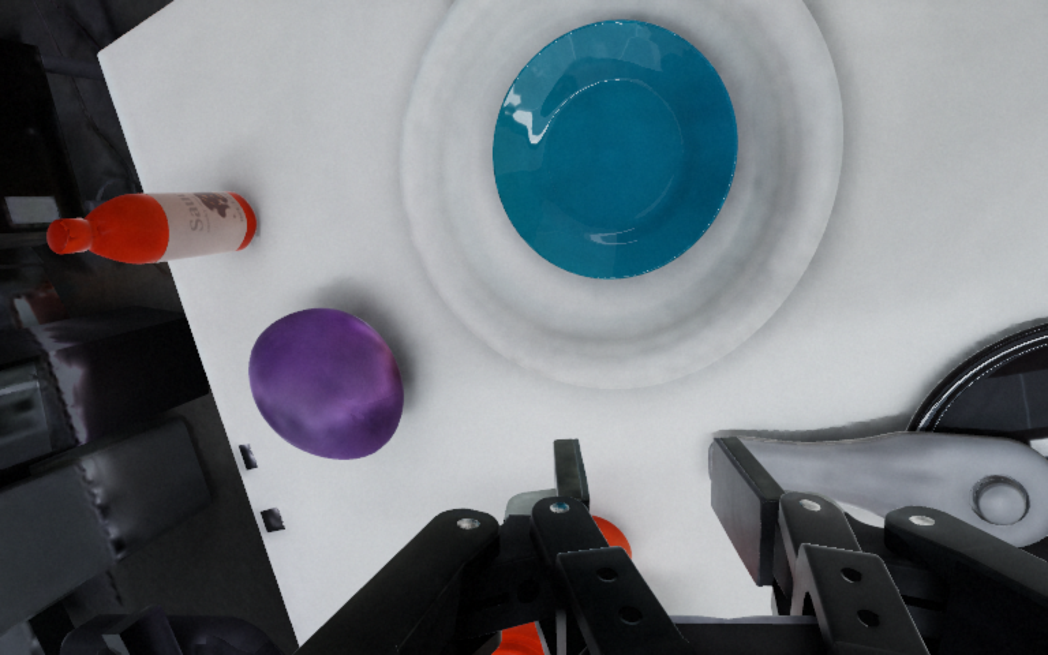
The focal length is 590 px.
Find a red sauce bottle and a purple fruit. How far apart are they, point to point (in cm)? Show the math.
Red sauce bottle: at (113, 221), depth ≈ 25.3 cm
Purple fruit: at (351, 403), depth ≈ 26.2 cm
Offset across the image ≈ 12.7 cm
Depth offset = 26.2 - 25.3 = 0.9 cm
Straight-line distance = √(offset across the image² + depth offset²) = √(12.7² + 0.9²) = 12.7 cm
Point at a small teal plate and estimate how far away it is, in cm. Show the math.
Position in the image: (620, 137)
Edge pixels: (524, 240), (706, 57)
Apparent span = √((706 - 524)² + (240 - 57)²) = 258 px
Physical span ≈ 9.8 cm
Distance = focal length · physical span / apparent span = 590 · 9.8 / 258 = 22.4 cm
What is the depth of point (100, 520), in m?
1.304
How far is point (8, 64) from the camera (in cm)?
121.1
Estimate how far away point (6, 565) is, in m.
1.139
